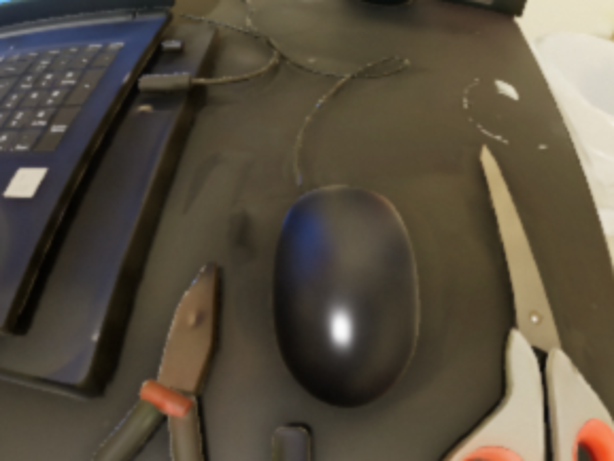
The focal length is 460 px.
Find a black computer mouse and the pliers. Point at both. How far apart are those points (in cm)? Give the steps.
Black computer mouse: at (351, 241), depth ≈ 16.7 cm
Pliers: at (194, 360), depth ≈ 16.8 cm
Gap across the image ≈ 7.4 cm
Depth gap = 16.8 - 16.7 = 0.1 cm
Distance = √(gap across the image² + depth gap²) = √(7.4² + 0.1²) = 7.4 cm
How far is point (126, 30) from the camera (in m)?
0.262
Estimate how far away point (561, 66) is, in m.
0.379
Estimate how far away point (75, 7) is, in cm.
27.1
